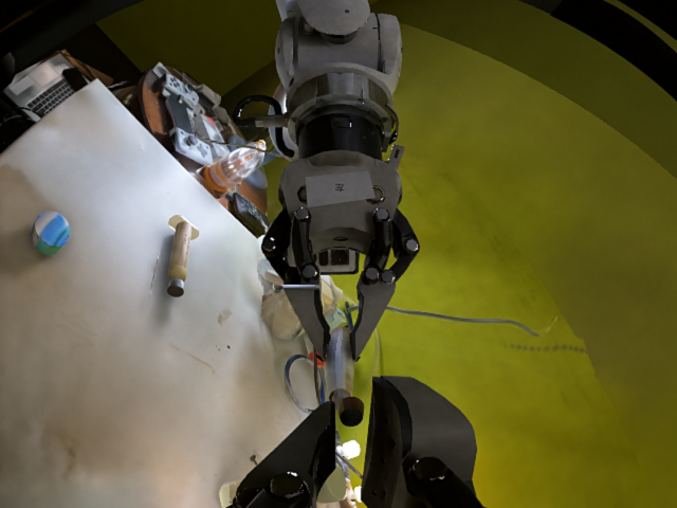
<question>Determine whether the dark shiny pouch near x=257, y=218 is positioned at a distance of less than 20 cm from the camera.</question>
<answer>No</answer>
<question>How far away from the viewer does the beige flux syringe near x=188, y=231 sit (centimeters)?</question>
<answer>Roughly 33.5 cm</answer>
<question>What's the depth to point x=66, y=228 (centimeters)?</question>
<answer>Roughly 19.1 cm</answer>
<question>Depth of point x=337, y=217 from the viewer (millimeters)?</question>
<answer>Roughly 189 mm</answer>
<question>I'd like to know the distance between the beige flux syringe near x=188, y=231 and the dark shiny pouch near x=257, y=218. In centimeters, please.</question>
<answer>Roughly 23.2 cm</answer>
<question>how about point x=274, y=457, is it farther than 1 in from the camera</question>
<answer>Yes</answer>
